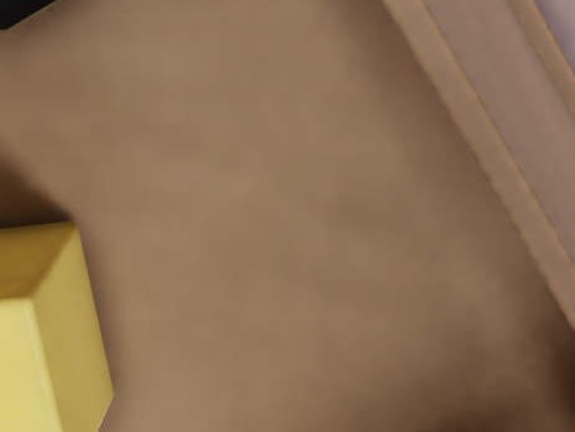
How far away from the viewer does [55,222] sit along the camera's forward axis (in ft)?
0.70

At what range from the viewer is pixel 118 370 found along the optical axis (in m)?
0.22

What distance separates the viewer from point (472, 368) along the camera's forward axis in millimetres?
214

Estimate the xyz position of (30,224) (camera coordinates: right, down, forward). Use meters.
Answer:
(-0.034, 0.001, 0.213)

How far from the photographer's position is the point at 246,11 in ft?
0.66

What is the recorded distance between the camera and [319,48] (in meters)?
0.20

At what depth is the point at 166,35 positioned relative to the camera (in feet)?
0.66

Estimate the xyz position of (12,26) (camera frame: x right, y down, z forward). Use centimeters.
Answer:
(-3.3, -2.3, 19.7)

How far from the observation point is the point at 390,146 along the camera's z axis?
0.20 m

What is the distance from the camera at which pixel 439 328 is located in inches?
8.36

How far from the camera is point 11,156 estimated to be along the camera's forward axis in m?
0.21
